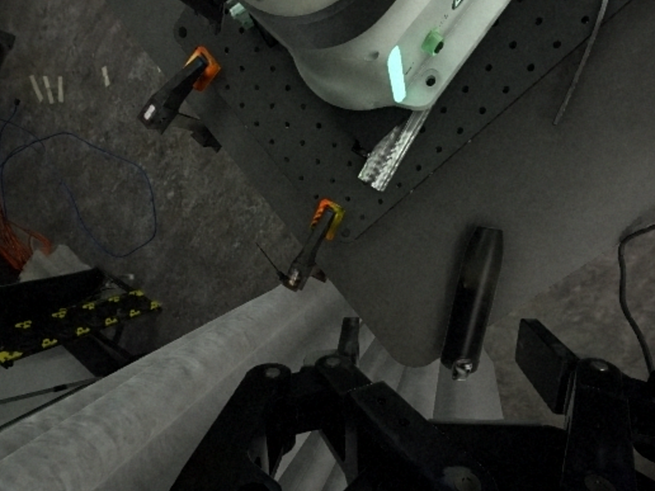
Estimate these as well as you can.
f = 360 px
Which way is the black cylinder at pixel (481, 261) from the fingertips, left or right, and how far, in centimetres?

7.8 centimetres right

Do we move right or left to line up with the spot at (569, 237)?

right

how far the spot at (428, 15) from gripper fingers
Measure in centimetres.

22.0 centimetres

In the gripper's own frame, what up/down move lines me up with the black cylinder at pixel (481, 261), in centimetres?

1.4 centimetres down

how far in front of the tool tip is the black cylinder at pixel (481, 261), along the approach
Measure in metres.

0.182 metres

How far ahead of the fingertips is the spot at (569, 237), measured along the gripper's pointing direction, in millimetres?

203 millimetres

